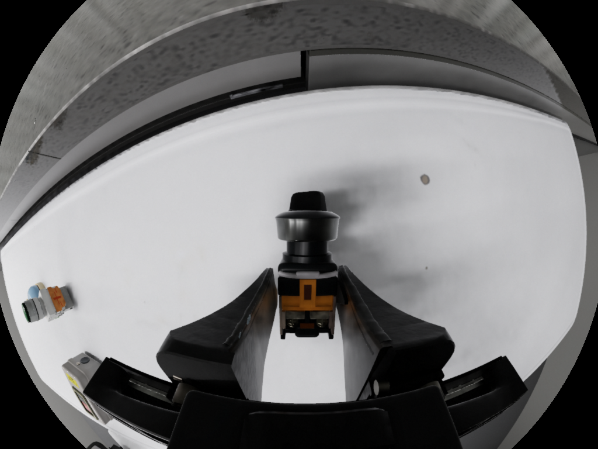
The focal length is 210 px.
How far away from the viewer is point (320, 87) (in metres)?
0.165

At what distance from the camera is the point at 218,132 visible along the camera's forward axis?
0.487 ft

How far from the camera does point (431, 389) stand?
0.021 metres

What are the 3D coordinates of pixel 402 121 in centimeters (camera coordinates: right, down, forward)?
(8.4, -8.4, 14.6)

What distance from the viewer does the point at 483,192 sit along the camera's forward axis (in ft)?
0.476

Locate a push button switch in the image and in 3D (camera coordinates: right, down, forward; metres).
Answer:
[70, 301], at (-0.302, 0.102, 0.150)

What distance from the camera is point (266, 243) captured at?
149mm

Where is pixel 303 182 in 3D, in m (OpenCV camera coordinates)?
(0.003, -0.030, 0.148)

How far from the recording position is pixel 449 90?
0.470 ft

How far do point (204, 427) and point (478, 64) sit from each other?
0.714 ft

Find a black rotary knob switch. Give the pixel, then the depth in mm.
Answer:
(311, 315), 96 mm

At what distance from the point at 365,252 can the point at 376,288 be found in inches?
1.18

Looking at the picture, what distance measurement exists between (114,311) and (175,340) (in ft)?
0.688

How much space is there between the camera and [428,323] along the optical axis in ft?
0.165

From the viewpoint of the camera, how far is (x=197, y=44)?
0.067m

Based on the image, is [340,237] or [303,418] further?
[340,237]

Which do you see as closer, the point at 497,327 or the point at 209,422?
the point at 209,422

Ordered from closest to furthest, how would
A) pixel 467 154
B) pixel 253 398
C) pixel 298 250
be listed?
pixel 253 398
pixel 298 250
pixel 467 154

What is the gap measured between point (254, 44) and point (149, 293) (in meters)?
0.202
